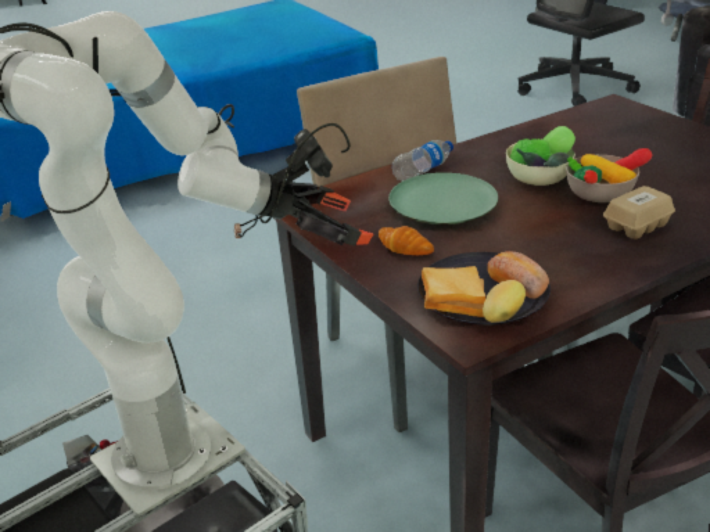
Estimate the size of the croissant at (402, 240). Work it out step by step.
Real span ≈ 10.8 cm
Edges: (381, 240), (428, 240)
Span in the image = 428 − 381 = 47 px
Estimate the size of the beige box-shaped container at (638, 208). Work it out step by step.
Real span ≈ 14.4 cm
Edges: (609, 227), (670, 196)
Span in the image = √((670 − 609)² + (227 − 196)²) = 68 px
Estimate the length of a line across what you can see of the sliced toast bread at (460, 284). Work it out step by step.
Real span ≈ 11.2 cm
Edges: (424, 284), (481, 284)
Span in the image = 481 − 424 = 57 px
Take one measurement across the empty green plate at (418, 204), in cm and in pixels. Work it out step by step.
Real span ≈ 26.0 cm
Edges: (390, 198), (497, 198)
Span in the image = 497 − 390 = 107 px
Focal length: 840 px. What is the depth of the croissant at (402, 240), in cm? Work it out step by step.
Distance = focal length × real span ÷ span in the image = 840 × 10.8 ÷ 47 = 193.0 cm
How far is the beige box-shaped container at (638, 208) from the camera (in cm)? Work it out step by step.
Distance = focal length × real span ÷ span in the image = 840 × 14.4 ÷ 68 = 177.9 cm
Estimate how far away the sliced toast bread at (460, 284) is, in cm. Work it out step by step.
Distance = focal length × real span ÷ span in the image = 840 × 11.2 ÷ 57 = 165.1 cm
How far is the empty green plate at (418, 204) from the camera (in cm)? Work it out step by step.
Distance = focal length × real span ÷ span in the image = 840 × 26.0 ÷ 107 = 204.1 cm
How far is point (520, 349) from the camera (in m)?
1.558
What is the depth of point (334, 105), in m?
2.536
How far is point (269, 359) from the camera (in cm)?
279.7
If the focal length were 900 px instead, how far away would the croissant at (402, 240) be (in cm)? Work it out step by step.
Distance = focal length × real span ÷ span in the image = 900 × 10.8 ÷ 47 = 206.8 cm
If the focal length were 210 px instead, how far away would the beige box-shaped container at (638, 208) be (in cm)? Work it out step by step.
Distance = focal length × real span ÷ span in the image = 210 × 14.4 ÷ 68 = 44.5 cm
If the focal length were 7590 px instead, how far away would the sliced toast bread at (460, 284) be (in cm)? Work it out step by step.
Distance = focal length × real span ÷ span in the image = 7590 × 11.2 ÷ 57 = 1491.4 cm
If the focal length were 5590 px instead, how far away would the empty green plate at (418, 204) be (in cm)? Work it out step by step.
Distance = focal length × real span ÷ span in the image = 5590 × 26.0 ÷ 107 = 1358.3 cm
